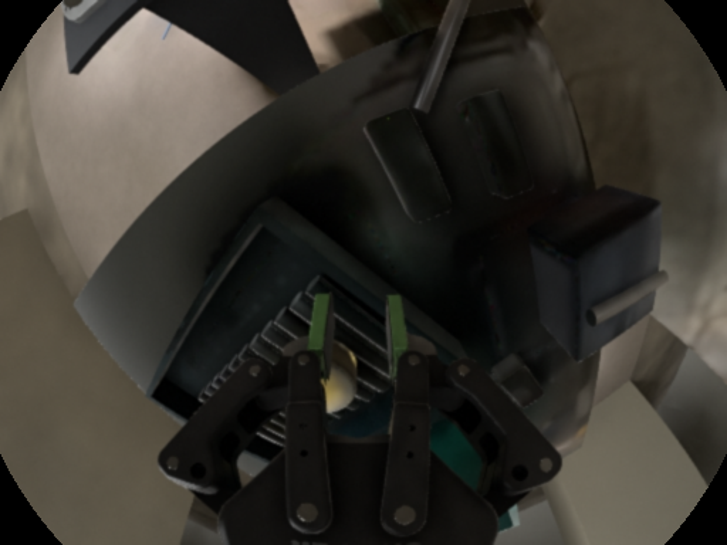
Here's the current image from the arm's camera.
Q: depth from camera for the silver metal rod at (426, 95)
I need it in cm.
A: 15.6 cm.
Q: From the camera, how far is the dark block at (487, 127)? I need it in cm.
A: 15.5 cm.
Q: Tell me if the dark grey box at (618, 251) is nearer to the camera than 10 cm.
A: No.
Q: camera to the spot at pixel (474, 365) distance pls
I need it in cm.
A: 9.7 cm.
